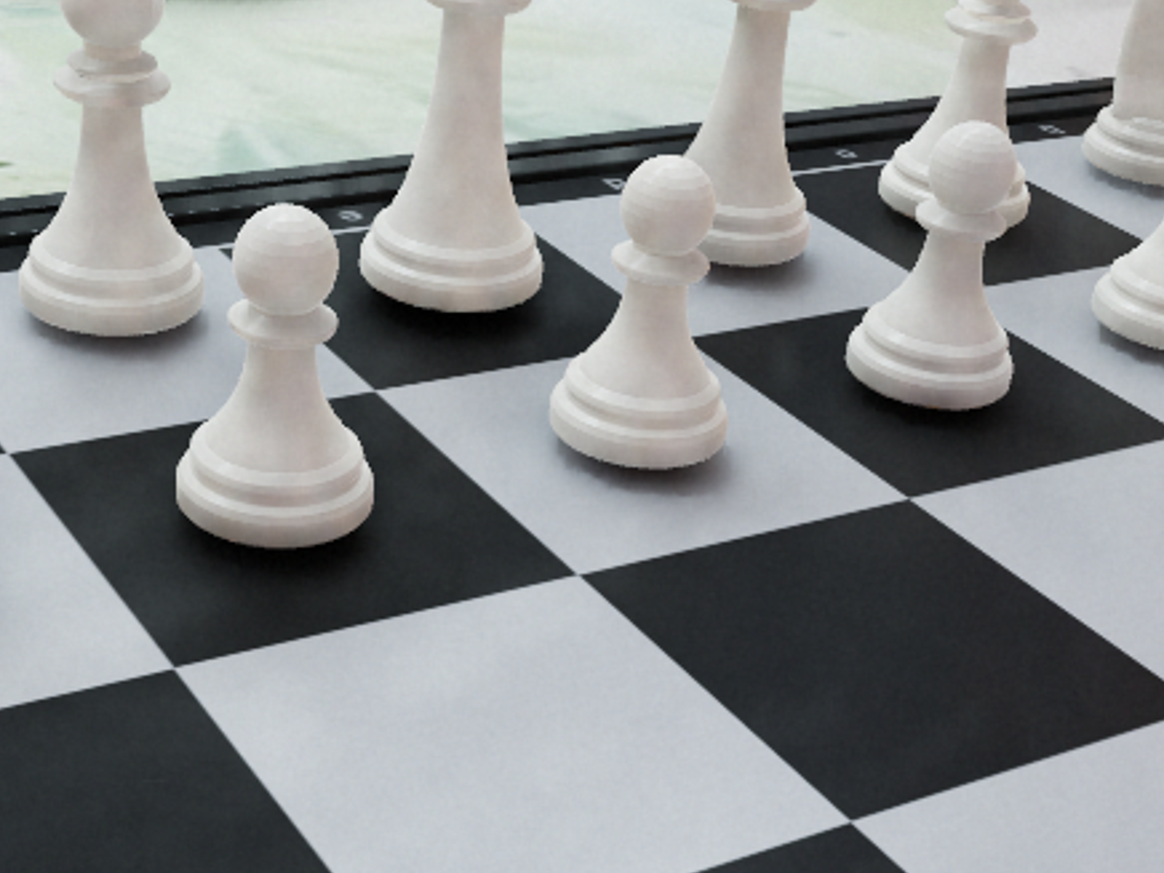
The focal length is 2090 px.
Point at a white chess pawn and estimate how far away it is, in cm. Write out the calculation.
Position in the image: (284, 484)
Opposite edges: (274, 206), (274, 547)
Size in pixels = 547 − 206 = 341 px
Actual size ≈ 2.7 cm
Distance from the camera = focal length × actual size ÷ size in pixels = 2090 × 2.7 ÷ 341 = 16.5 cm
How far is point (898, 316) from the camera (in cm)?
20.1
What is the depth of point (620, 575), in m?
0.17
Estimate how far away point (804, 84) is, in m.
0.34
